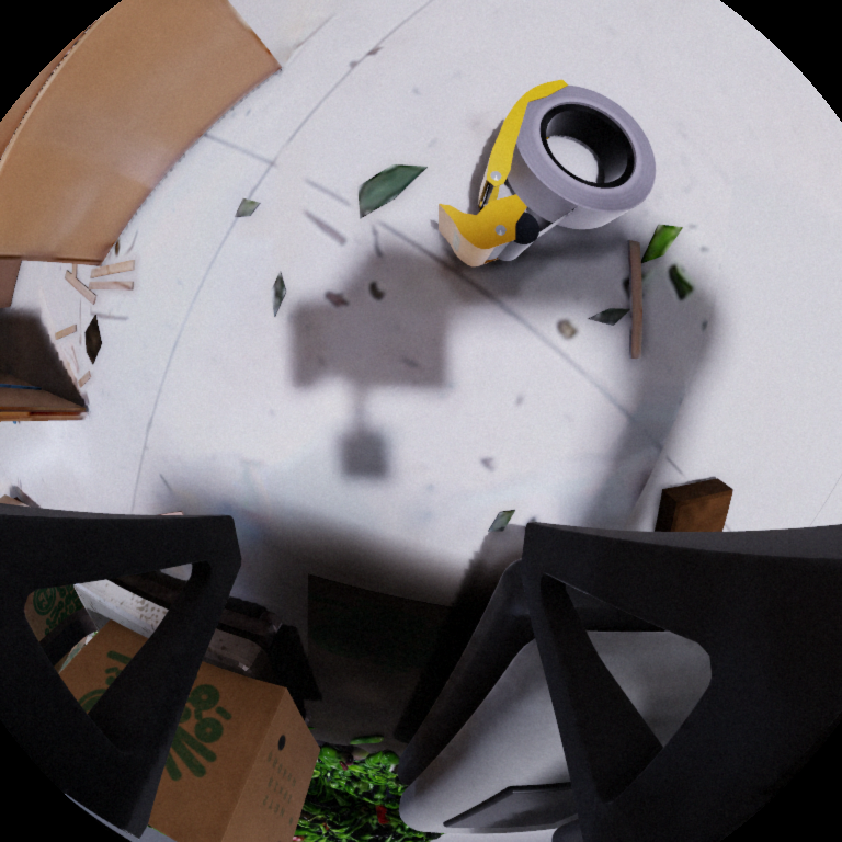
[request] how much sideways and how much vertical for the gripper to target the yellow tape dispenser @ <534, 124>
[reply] right 8.7 centimeters and up 21.1 centimeters
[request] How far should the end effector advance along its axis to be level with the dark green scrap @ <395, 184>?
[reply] ~18.8 centimeters
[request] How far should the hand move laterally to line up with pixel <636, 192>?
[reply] right 16.0 centimeters
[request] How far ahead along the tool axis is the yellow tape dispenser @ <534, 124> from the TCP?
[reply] ~12.6 centimeters
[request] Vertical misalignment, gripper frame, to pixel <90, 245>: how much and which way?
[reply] up 19.2 centimeters
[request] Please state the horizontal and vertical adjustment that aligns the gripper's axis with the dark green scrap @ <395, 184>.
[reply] left 0.9 centimeters and up 18.7 centimeters
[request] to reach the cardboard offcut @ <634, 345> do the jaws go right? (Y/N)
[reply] Y
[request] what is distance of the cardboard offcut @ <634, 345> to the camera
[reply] ~25.1 centimeters
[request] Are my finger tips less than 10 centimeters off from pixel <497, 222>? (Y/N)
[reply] N
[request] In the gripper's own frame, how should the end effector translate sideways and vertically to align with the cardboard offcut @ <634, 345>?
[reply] right 18.6 centimeters and up 6.3 centimeters
